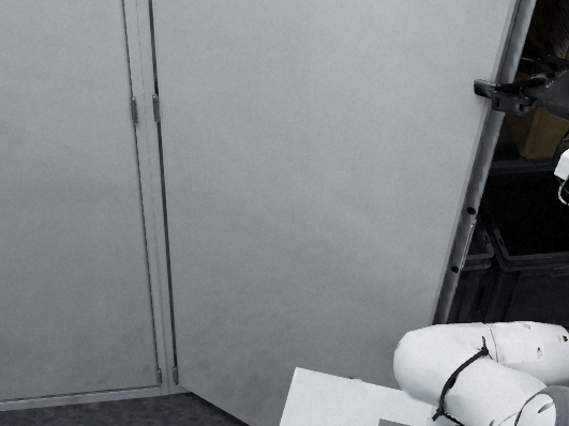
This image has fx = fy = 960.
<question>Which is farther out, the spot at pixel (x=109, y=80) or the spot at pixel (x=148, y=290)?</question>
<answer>spot at pixel (x=148, y=290)</answer>
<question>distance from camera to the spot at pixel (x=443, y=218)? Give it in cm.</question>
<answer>160</answer>
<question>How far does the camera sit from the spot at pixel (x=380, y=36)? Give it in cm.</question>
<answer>144</answer>
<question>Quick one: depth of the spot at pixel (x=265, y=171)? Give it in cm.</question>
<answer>179</answer>
